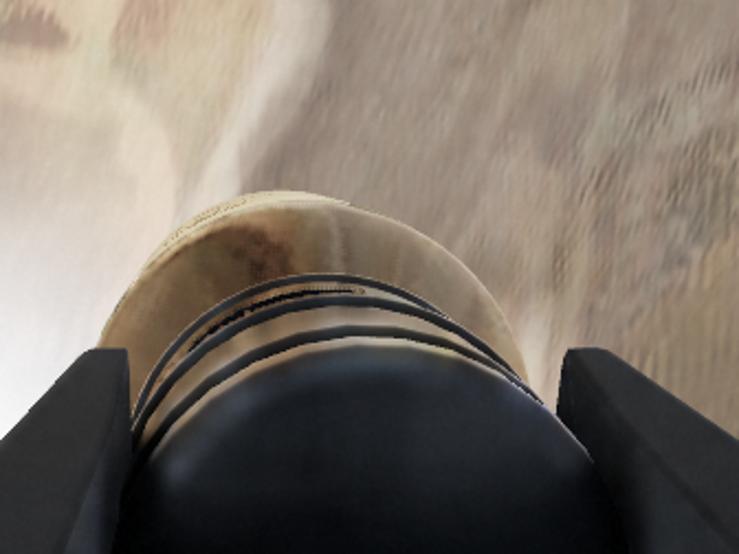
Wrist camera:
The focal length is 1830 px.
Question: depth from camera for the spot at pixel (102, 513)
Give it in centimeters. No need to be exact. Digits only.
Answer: 10

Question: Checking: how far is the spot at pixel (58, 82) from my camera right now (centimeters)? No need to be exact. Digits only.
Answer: 35

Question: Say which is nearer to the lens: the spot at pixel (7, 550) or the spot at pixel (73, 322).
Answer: spot at pixel (7, 550)

